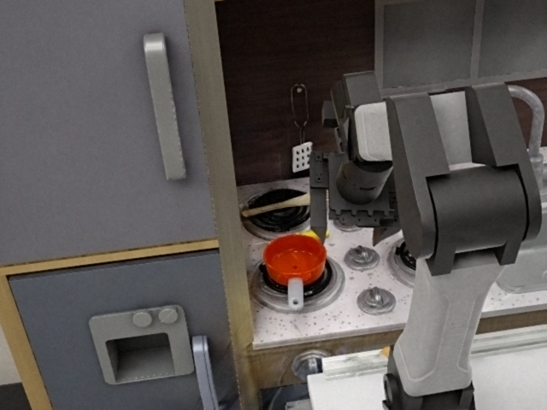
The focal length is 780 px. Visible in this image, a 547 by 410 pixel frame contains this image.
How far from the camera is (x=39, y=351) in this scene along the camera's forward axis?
100.2cm

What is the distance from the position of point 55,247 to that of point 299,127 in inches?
19.97

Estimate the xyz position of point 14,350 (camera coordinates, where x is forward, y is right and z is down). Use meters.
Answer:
(1.021, -0.340, 0.191)

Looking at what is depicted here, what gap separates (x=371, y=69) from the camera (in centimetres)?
125.4

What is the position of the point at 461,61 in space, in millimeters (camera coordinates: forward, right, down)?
(1265, 305, -233)

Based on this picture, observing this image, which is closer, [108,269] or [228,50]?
[108,269]

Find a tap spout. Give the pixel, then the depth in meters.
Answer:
[536, 112], 1.175 meters

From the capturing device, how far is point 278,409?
1.119 metres

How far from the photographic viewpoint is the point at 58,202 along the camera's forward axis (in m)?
0.879

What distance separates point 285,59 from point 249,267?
13.14 inches

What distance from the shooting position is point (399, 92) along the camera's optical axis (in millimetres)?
1282

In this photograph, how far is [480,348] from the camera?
92.7cm

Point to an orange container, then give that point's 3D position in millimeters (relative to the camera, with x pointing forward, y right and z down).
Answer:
(306, 266), at (1125, 48, 88)

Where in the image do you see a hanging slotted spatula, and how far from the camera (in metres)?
(308, 145), 1.304 metres

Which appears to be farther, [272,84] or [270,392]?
[272,84]

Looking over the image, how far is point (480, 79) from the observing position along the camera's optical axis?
4.219 ft

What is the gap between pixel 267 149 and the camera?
1.316 m

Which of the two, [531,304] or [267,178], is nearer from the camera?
[531,304]

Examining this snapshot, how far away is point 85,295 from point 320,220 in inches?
12.04

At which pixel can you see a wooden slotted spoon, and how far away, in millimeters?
(294, 202), 1256 millimeters

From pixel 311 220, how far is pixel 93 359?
34.1 cm
